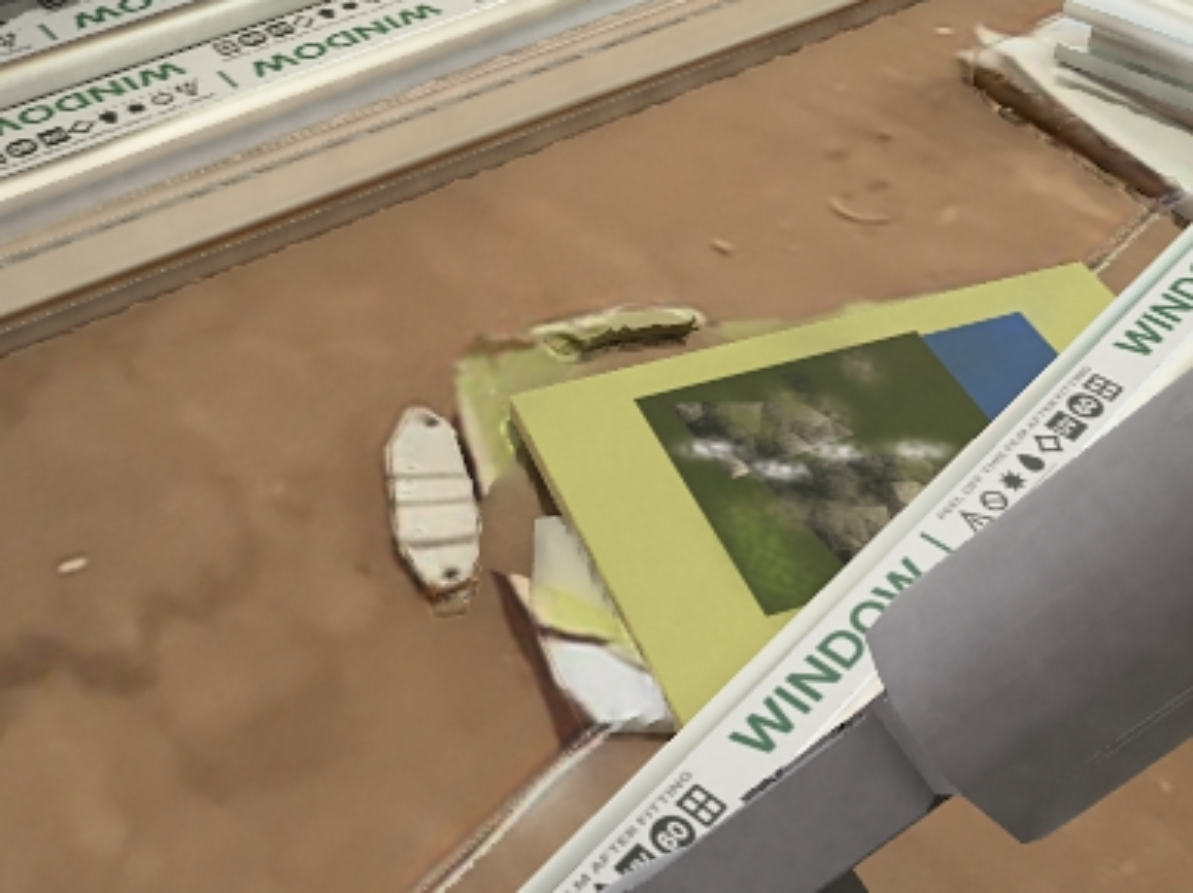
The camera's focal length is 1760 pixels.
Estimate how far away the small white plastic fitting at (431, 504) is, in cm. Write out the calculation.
Physical size ≈ 3.4 cm
Edge pixels: (396, 510), (475, 498)
Apparent size = √((475 − 396)² + (510 − 498)²) = 80 px
Distance = focal length × physical size / apparent size = 1760 × 3.4 / 80 = 74.8 cm
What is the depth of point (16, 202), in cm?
81.8
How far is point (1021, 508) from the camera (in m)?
0.33
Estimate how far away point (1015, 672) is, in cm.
31.7
